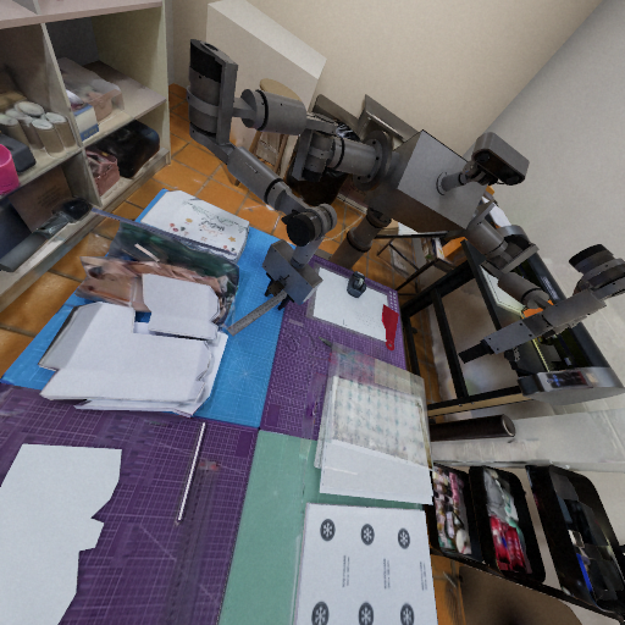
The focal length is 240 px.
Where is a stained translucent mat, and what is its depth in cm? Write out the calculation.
Position in the image: (382, 399)
Edge pixels: (369, 455), (393, 366)
Apparent size = sqrt((393 - 369)^2 + (455 - 366)^2) = 92 px
True size ≈ 25.8 cm
Depth = focal length * true size / apparent size = 240 * 25.8 / 92 = 67.3 cm
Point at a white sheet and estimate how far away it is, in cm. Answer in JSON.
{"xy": [336, 302], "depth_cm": 81.0}
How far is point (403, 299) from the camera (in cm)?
234.7
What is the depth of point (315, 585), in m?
0.434
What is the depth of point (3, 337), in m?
1.007
